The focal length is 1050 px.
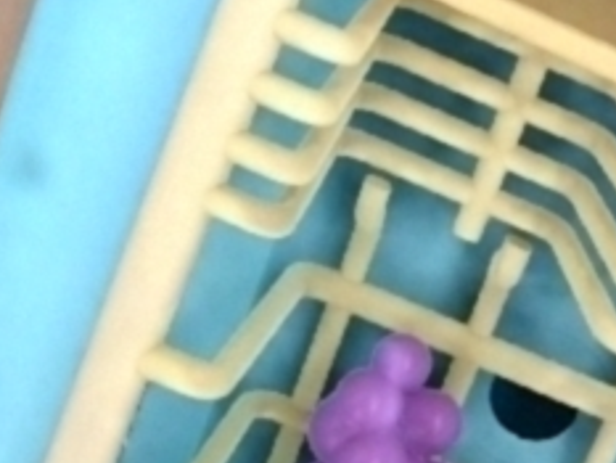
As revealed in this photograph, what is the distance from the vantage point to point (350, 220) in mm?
186

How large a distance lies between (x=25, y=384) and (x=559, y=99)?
0.313 ft

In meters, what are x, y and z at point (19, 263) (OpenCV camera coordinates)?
(-0.037, 0.004, 0.141)

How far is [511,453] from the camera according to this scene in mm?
193

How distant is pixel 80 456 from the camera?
138 mm

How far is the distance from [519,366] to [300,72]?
0.07 meters

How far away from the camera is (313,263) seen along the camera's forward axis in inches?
7.46

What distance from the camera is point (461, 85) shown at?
16.0cm

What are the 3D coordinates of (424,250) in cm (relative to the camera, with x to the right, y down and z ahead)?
(2.1, 0.3, 18.5)

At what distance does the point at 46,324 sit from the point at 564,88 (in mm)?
91

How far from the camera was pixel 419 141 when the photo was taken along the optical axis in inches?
7.12

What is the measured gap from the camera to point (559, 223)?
0.530 ft

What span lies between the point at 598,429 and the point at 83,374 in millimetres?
100

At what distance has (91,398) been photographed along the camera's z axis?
135 mm

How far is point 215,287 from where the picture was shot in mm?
160

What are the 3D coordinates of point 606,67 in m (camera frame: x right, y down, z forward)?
(0.033, -0.018, 0.114)
